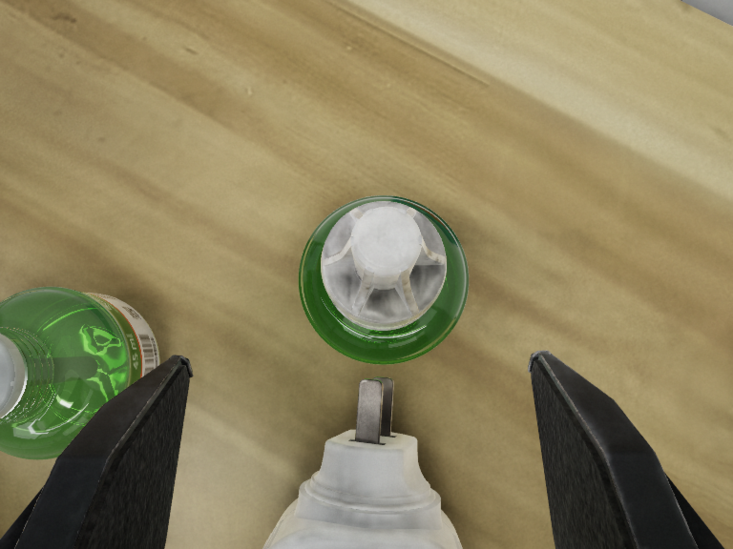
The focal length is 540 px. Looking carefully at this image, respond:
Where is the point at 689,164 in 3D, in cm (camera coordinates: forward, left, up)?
(17.1, -10.2, 3.5)

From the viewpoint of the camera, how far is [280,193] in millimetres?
173

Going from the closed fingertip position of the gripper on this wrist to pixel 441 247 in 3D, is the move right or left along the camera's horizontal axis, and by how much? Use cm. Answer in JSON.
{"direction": "right", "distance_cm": 1.8}

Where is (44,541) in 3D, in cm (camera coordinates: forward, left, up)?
(6.2, 3.7, -3.1)

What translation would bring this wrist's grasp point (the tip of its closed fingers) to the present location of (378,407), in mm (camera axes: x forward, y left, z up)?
(35, -5, -15)

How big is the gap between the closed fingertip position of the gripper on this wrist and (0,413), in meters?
0.08

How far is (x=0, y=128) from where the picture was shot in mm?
179

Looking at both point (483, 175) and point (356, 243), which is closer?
point (356, 243)

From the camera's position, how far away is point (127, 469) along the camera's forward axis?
74mm

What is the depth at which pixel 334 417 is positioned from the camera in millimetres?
164

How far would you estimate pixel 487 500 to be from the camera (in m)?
0.16

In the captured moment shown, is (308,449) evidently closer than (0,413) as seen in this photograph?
No

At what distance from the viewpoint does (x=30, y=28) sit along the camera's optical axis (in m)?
0.18

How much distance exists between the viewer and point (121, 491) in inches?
2.83

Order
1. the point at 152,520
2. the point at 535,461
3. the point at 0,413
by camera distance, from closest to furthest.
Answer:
the point at 152,520 → the point at 0,413 → the point at 535,461

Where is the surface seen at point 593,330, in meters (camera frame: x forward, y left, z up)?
(0.165, -0.069, -0.017)

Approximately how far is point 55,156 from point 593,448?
0.588 feet

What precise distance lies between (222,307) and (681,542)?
13.6 centimetres

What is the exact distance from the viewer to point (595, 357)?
0.16 m

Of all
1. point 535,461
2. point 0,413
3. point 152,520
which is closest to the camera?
point 152,520

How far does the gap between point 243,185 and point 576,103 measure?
11.0cm

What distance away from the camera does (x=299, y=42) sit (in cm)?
18.0

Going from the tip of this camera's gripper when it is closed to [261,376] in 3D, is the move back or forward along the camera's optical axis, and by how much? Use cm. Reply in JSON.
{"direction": "forward", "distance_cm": 6.5}

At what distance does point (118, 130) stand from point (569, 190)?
0.481ft

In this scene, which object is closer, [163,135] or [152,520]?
[152,520]

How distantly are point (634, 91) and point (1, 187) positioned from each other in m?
0.21

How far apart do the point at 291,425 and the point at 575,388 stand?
0.330ft
